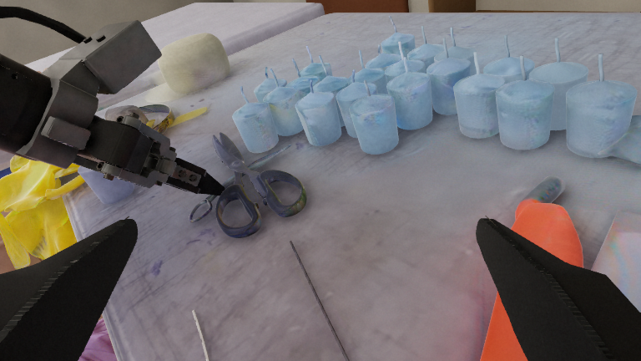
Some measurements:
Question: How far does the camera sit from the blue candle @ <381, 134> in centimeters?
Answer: That's 33.9 centimetres.

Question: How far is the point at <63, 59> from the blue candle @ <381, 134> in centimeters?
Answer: It's about 23.0 centimetres.

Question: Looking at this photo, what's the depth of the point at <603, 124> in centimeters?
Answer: 25.8 centimetres or so.

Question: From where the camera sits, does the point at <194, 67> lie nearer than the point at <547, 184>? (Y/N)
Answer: N.

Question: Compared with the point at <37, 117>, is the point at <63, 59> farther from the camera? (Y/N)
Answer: Y.

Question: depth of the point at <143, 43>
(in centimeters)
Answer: I'd estimate 26.3 centimetres.

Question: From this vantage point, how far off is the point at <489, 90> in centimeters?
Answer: 30.6 centimetres from the camera.

